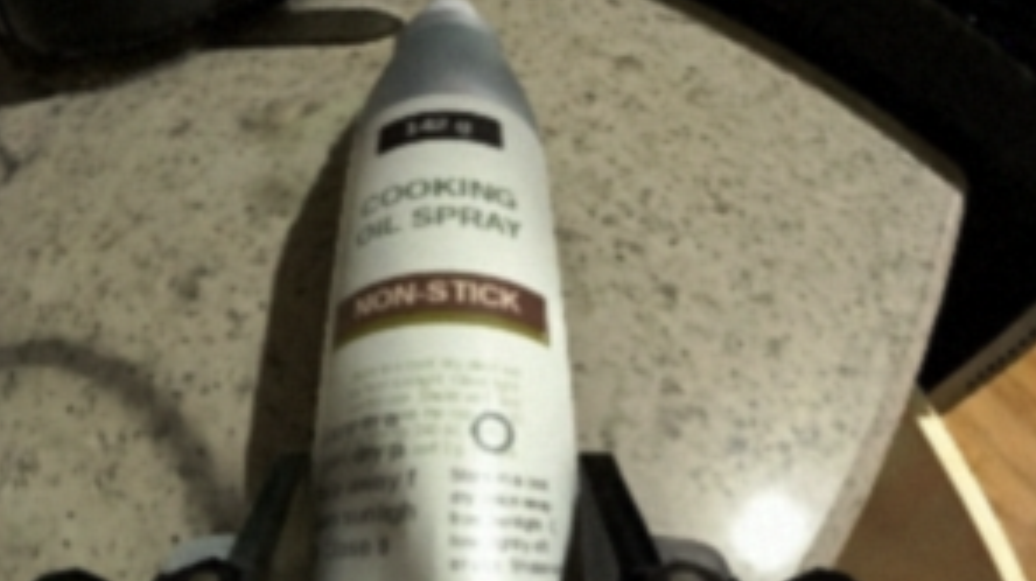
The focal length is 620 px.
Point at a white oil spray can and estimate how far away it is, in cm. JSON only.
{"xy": [414, 460], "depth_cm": 9.7}
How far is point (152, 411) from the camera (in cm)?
16.8
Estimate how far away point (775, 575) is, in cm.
14.3
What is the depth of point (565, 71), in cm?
24.1
